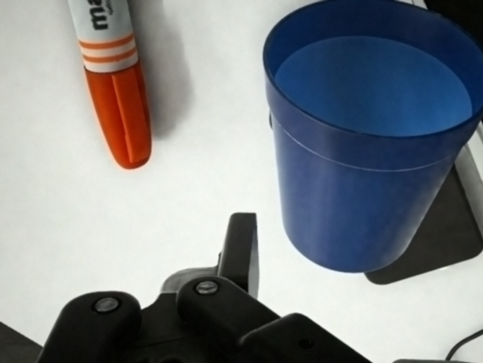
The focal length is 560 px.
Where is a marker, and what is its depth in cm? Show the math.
Location: (106, 39)
Edges: (78, 38), (132, 27)
Span in pixels = sqrt((132 - 78)^2 + (38 - 27)^2) = 55 px
True span ≈ 2.0 cm
Distance from the camera = focal length * true span / span in pixels = 560 * 2.0 / 55 = 20.4 cm
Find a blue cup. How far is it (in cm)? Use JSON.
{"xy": [345, 137], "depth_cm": 16.1}
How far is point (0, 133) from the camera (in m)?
0.259
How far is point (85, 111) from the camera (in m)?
0.251
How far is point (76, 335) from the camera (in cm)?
9.7
